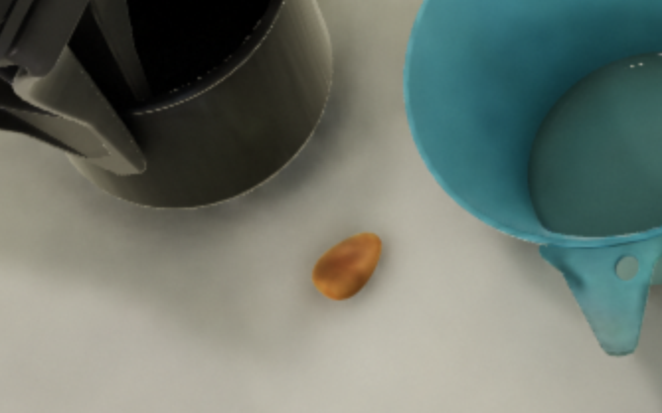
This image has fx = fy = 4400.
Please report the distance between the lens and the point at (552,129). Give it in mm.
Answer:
1067 mm
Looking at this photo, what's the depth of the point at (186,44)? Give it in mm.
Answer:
1088 mm
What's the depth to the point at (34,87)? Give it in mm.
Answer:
954 mm
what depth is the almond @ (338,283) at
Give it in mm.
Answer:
1060 mm
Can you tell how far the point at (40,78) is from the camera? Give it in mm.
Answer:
925 mm
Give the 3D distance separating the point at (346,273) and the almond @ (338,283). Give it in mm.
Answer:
3 mm
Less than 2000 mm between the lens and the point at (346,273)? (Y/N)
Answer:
Y
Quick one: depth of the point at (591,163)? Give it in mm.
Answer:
1061 mm
